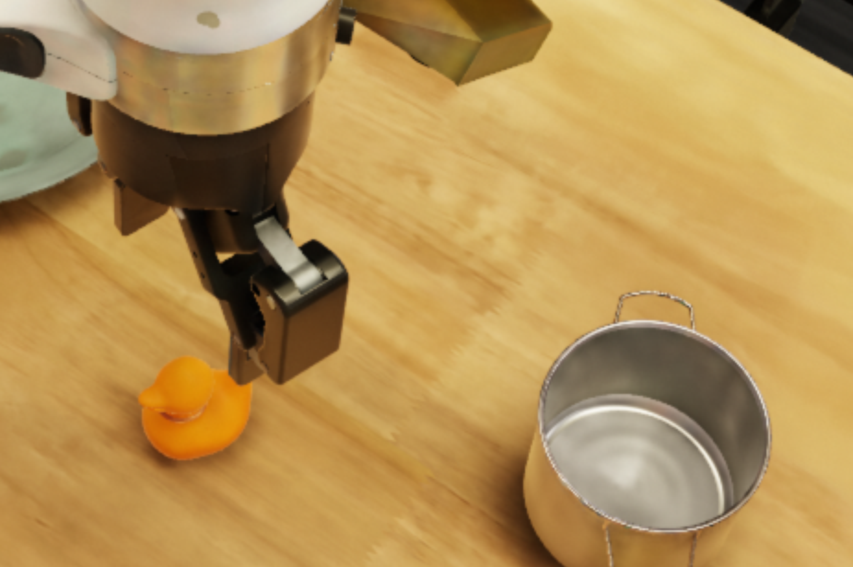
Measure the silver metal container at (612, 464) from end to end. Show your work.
True size ≈ 11.1 cm
Edges: (545, 544), (736, 361)
Size in the image = √((736 - 545)² + (544 - 361)²) = 265 px
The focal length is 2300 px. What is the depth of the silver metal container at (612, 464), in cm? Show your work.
Distance from the camera = focal length · true size / size in the image = 2300 · 11.1 / 265 = 96.3 cm
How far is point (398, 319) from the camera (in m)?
1.031
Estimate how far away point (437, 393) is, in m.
1.011
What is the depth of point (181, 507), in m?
0.972
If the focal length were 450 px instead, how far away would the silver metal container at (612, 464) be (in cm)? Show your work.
Distance from the camera = focal length · true size / size in the image = 450 · 11.1 / 265 = 18.8 cm
